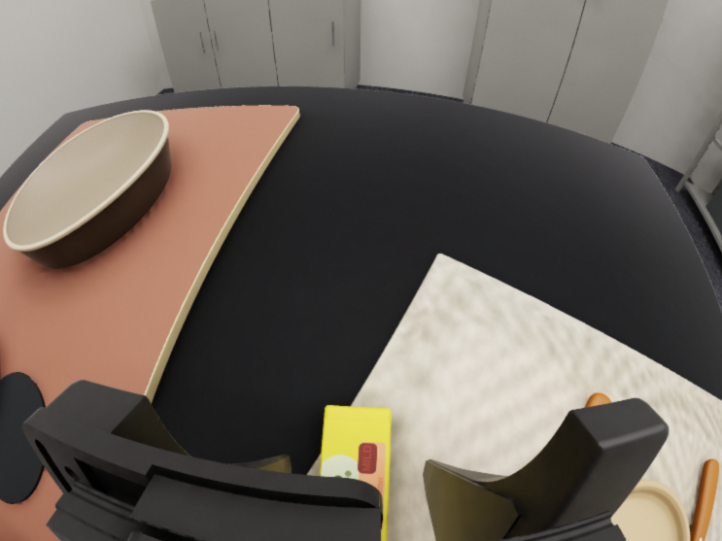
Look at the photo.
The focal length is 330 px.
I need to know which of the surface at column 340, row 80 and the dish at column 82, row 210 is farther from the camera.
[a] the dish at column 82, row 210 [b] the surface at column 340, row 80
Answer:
[b] the surface at column 340, row 80
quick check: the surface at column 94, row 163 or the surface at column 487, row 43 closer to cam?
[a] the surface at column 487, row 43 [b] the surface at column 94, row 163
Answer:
[b] the surface at column 94, row 163
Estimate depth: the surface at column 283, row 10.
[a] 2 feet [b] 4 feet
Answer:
[b] 4 feet
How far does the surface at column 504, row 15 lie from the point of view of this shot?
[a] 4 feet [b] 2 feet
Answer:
[a] 4 feet
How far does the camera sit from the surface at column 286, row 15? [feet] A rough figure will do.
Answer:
4 feet
